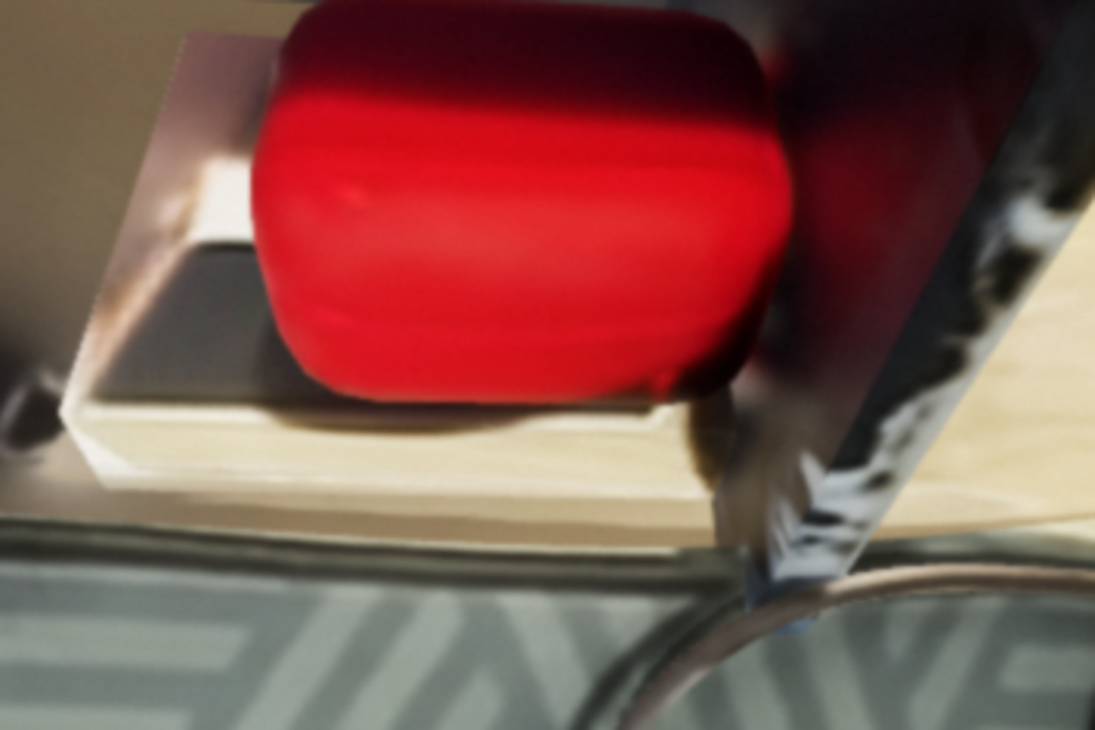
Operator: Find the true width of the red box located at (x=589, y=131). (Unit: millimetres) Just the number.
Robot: 58
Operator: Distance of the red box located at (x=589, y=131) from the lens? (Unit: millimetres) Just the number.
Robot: 110
